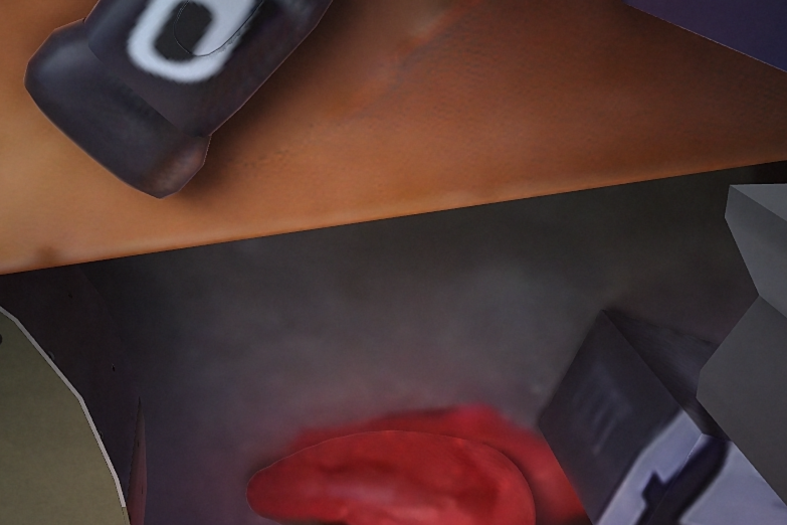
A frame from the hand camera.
gripper has to go left to reach the surface at <67, 95>? (yes/no) Yes.
Looking at this frame, how far are the fingertips from the surface at <288, 47> in cm? Number only. 18
Compute the depth of the surface at <67, 95> in camera coordinates. Measure in cm. Number only. 27
In a straight line, how far is the surface at <773, 13> from the fingertips in cm? Number only. 14
